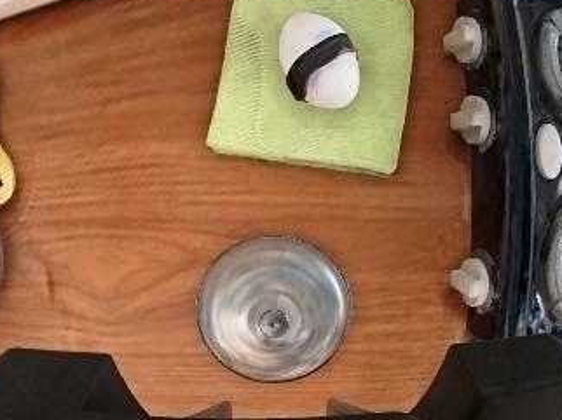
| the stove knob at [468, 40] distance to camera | 198 millimeters. |
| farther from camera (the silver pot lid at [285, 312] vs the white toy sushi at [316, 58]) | The silver pot lid. |
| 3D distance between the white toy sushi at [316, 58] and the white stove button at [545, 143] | 129 millimeters. |
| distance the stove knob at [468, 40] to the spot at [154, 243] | 212 millimeters. |
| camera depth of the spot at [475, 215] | 227 millimeters. |
